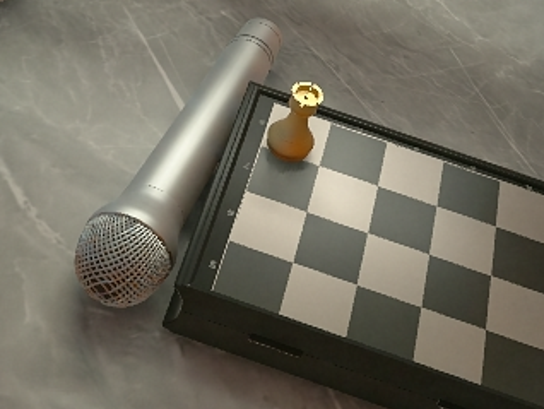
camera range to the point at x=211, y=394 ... 51.7 cm
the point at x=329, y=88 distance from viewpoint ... 67.4 cm
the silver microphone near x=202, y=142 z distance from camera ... 56.6 cm
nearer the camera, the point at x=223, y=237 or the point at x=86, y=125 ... The point at x=223, y=237
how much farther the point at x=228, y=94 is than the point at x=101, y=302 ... 8.3 cm
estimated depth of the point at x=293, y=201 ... 55.0 cm
